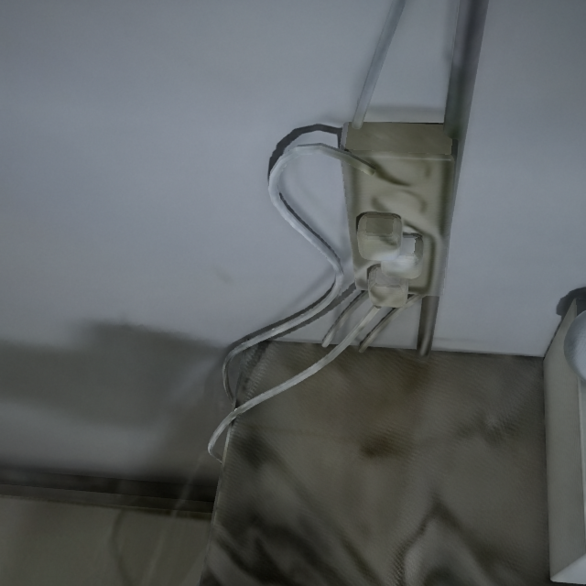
Question: In terms of distance from the camera, by what margin does the surface at [506, 394] exceed the white plug cable near [385, 293], in cm?
Answer: 19.4

Question: i need the depth for the surface at [364, 297]
[cm]
Answer: 73.2

Question: Which is nearer to the camera, would you say: the surface at [55, 412] or the surface at [276, 292]?
Answer: surface at [276, 292]

Question: Which one is closer to the lens, the surface at [418, 158] or the surface at [138, 483], in this image?
Answer: surface at [418, 158]

